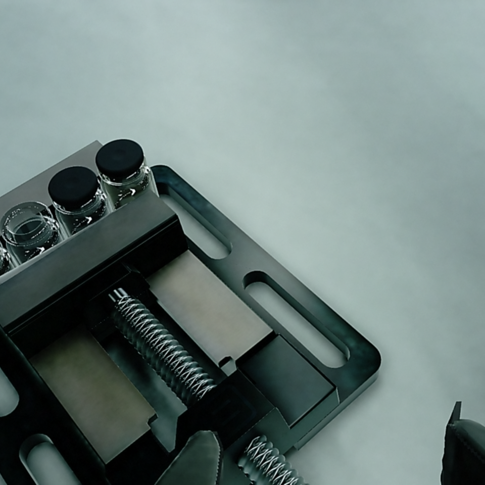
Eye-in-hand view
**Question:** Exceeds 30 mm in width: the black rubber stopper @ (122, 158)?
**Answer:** no

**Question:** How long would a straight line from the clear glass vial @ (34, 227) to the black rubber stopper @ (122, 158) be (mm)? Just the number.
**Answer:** 46

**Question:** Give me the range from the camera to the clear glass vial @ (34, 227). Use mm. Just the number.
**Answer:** 272

